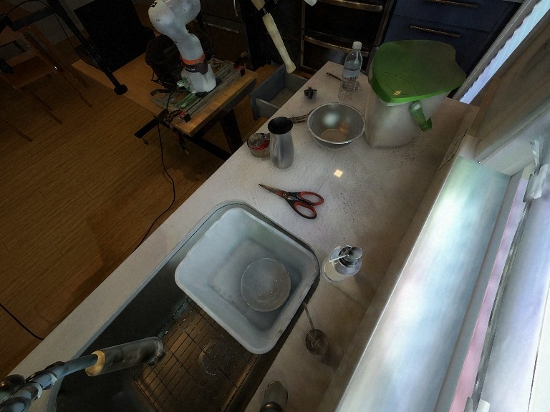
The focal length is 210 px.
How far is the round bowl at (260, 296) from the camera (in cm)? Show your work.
Actual size ≈ 17.0 cm
Edge pixels: (265, 258), (265, 311)
Size in the image = 311 - 258 = 53 px
Depth = focal length × actual size / size in the image = 210 × 17.0 / 53 = 67.4 cm
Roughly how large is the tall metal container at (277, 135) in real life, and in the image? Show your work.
Actual size ≈ 16.6 cm
Edge pixels: (279, 116), (282, 168)
Size in the image = √((282 - 279)² + (168 - 116)²) = 52 px
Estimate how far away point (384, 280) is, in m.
0.52
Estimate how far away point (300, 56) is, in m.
2.22
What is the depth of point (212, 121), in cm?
118.7
